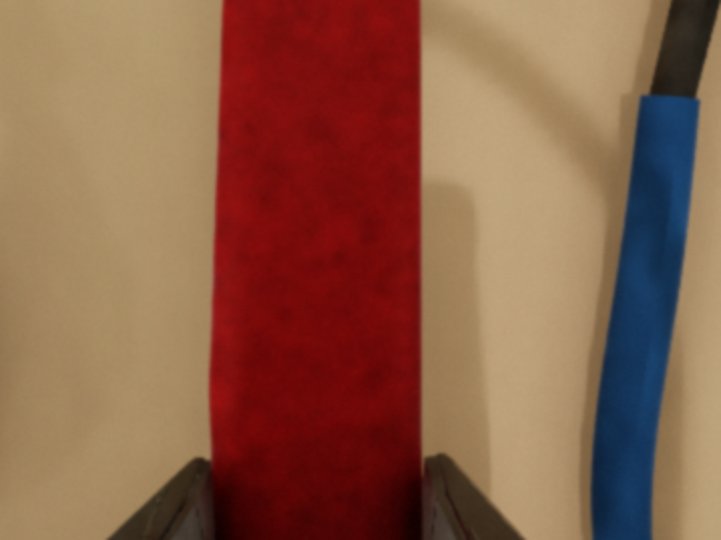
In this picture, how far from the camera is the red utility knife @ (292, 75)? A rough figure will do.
around 13 cm
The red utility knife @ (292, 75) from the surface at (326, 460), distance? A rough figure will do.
around 4 cm
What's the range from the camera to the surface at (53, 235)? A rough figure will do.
around 17 cm
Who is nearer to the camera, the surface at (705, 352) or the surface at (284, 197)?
the surface at (284, 197)
